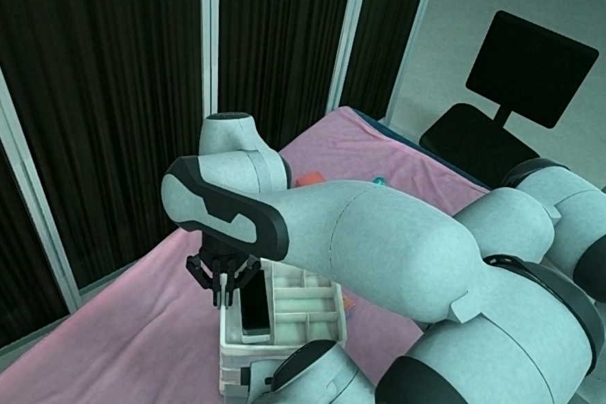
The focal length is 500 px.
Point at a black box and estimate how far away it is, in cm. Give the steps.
Position in the image: (254, 300)
Edge pixels: (239, 308), (267, 305)
Size in the image = √((267 - 239)² + (308 - 305)²) = 28 px
True size ≈ 4.9 cm
Depth = focal length × true size / size in the image = 500 × 4.9 / 28 = 87.5 cm
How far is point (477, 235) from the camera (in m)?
0.593
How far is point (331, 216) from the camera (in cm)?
48.6
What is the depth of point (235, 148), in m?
0.726
